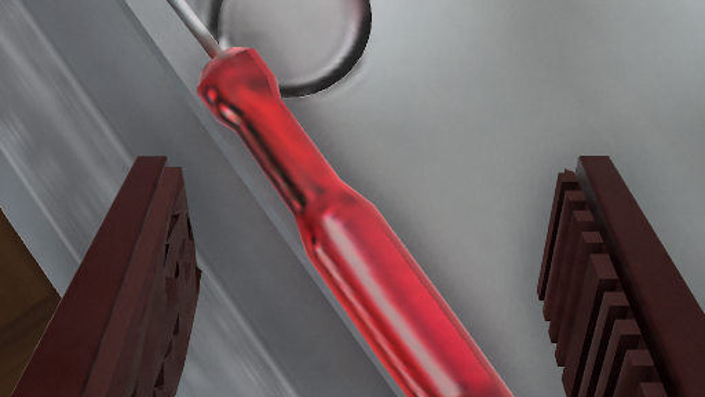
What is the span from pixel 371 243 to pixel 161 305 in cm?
3.2

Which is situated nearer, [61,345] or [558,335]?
[61,345]

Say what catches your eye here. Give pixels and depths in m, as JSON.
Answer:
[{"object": "red handled screwdriver", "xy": [296, 166], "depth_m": 0.110}]

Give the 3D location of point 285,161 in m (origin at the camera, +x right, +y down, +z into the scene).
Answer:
(-0.009, -0.005, 0.110)

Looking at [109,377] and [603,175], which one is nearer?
[109,377]

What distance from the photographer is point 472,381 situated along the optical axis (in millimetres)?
105

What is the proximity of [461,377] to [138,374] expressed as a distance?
4.5 cm

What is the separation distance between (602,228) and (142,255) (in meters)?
0.052

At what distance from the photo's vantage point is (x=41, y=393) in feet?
0.222

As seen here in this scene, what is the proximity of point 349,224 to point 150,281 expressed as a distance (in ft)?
0.108

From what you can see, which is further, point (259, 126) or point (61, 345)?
point (259, 126)

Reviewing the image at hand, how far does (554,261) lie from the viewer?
0.100 meters

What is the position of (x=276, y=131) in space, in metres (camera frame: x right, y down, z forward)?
(-0.011, -0.009, 0.110)

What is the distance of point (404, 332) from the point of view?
105 mm

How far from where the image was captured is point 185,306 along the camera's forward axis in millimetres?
99

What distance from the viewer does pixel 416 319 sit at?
0.105 m

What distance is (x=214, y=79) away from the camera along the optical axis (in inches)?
4.35

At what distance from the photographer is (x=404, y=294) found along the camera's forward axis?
0.348ft
